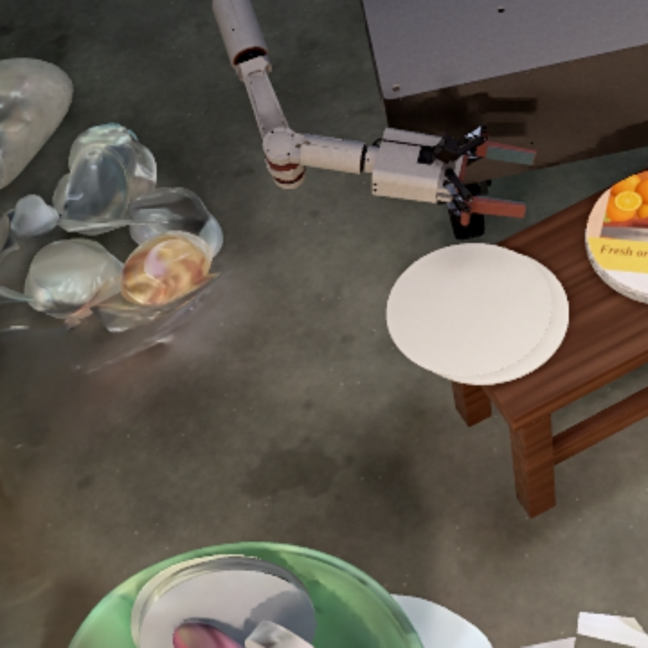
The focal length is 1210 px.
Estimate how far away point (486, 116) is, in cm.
164.9
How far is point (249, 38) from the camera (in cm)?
160.9
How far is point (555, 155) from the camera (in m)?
1.726
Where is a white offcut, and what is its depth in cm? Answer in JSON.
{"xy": [607, 625], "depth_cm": 154.8}
